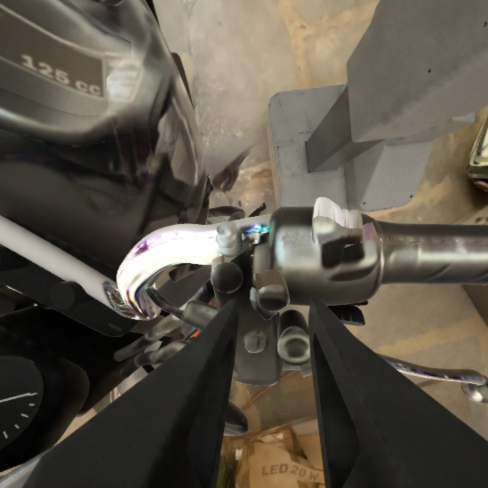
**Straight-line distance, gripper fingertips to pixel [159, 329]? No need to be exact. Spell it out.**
Fourteen centimetres

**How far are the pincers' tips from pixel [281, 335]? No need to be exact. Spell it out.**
Three centimetres

